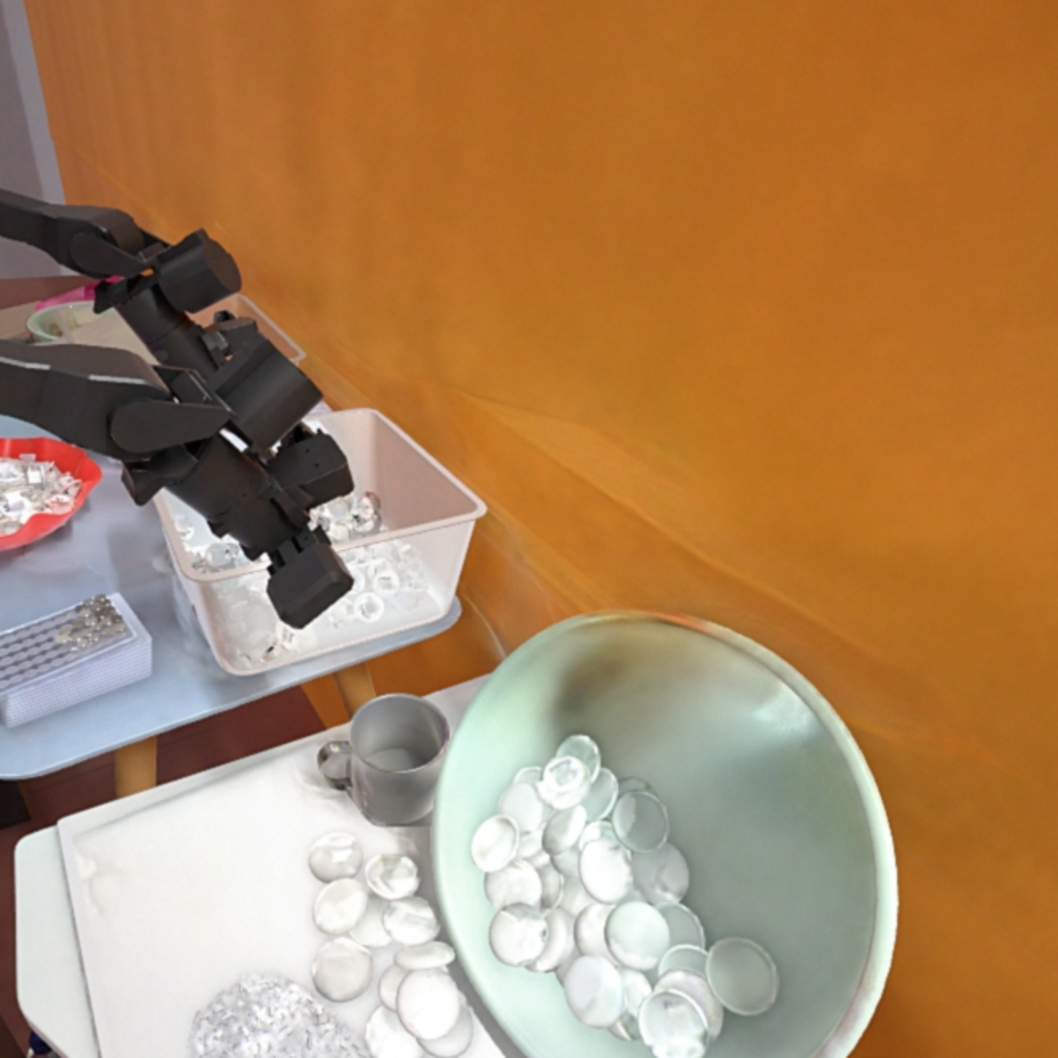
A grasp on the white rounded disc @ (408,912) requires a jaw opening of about 1.8 in.
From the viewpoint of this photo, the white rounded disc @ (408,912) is 22.5 in away.
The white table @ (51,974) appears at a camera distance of 21.4 in.
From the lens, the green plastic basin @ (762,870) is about 20.4 in away.
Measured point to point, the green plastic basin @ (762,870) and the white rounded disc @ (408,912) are 10.4 in apart.
